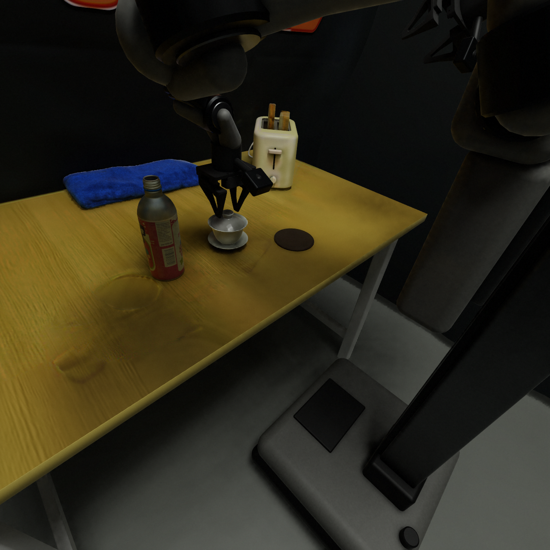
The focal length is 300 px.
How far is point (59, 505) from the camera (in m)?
0.781
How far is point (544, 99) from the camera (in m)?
0.221
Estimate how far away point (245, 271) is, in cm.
63.2
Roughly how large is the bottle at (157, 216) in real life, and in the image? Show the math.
Actual span ≈ 19.7 cm
Edge pixels: (148, 175), (171, 280)
Span in pixels = √((171 - 148)² + (280 - 175)²) = 107 px
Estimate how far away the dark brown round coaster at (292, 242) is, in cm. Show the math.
Actual span ≈ 9.9 cm
Edge pixels: (273, 237), (314, 241)
Span in pixels = √((314 - 273)² + (241 - 237)²) = 41 px
Depth = focal length · actual span / span in pixels = 300 · 9.9 / 41 = 72.4 cm
